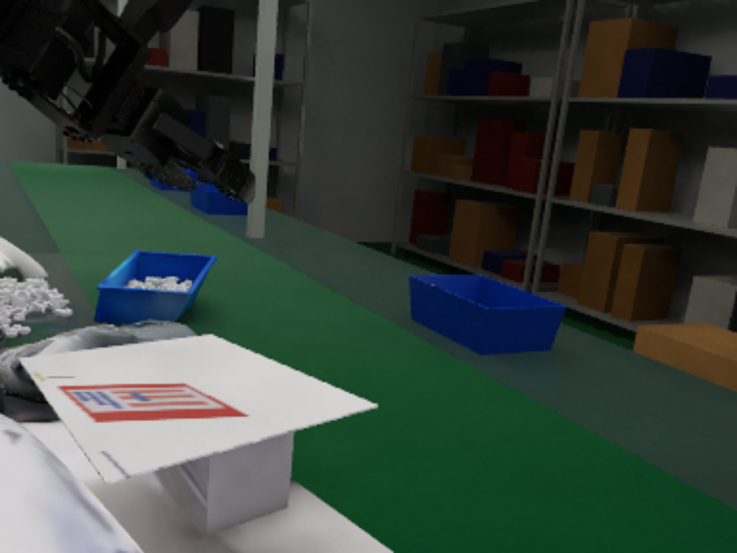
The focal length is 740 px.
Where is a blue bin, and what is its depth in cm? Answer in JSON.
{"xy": [112, 306], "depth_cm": 114.9}
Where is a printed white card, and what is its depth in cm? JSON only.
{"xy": [110, 400], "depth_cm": 60.8}
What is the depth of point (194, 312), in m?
1.27
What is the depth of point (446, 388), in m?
1.00
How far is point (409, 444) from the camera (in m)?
0.81
